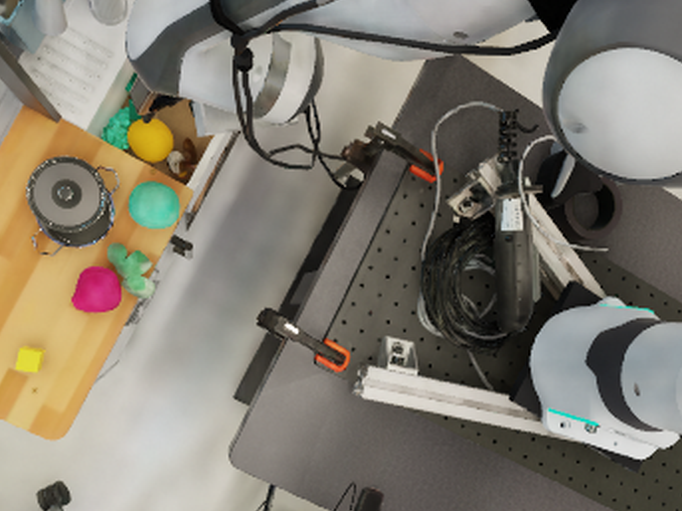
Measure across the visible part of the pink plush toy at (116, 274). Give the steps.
Real size ≈ 10.5 cm
Edge pixels: (75, 289), (150, 263)
Size in the image = sqrt((150 - 75)^2 + (289 - 263)^2) = 79 px
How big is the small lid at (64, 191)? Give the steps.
Real size ≈ 10.0 cm
Edge pixels: (38, 165), (95, 222)
Size in the image = sqrt((95 - 38)^2 + (222 - 165)^2) = 81 px
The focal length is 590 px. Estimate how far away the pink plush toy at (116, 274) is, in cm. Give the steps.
Depth = focal length * real size / size in the image = 590 * 10.5 / 79 = 78.4 cm
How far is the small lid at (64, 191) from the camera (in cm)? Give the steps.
Depth = focal length * real size / size in the image = 590 * 10.0 / 81 = 72.8 cm
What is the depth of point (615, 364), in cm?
61.0
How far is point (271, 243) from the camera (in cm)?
144.5
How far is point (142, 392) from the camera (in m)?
1.391
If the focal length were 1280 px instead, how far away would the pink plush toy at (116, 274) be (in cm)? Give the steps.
Depth = focal length * real size / size in the image = 1280 * 10.5 / 79 = 170.1 cm
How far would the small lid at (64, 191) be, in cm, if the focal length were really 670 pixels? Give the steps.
Depth = focal length * real size / size in the image = 670 * 10.0 / 81 = 82.7 cm
